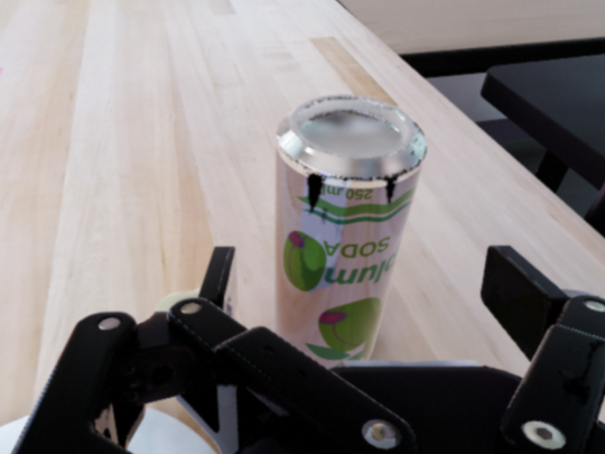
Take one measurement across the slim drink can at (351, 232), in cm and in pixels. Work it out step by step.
Physical span ≈ 5.0 cm
Endpoints: (274, 212), (401, 246)
Span in the image = √((401 − 274)² + (246 − 212)²) = 131 px
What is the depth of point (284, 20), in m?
0.631
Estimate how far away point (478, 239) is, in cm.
31.1
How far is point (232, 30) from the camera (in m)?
0.600
